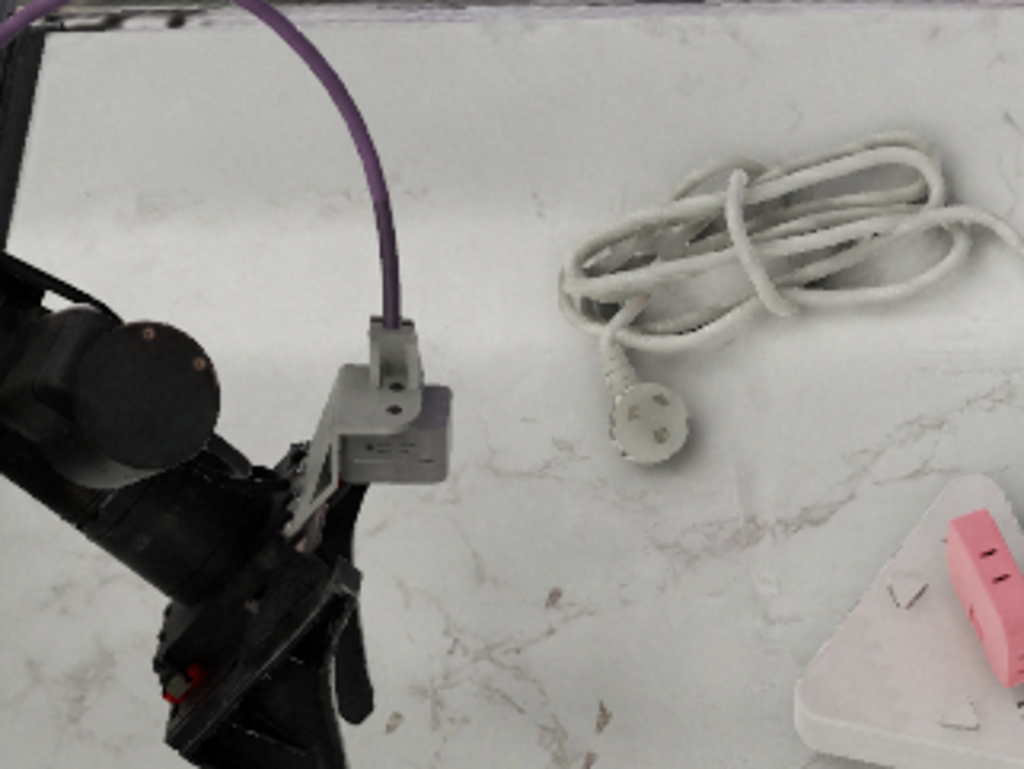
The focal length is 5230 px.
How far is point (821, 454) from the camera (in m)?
2.277
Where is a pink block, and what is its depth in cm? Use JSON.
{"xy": [1016, 658], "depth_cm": 213.6}
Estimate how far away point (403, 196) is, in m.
2.374
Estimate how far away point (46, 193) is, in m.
2.404
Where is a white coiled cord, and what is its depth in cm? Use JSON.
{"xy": [645, 410], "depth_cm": 227.6}
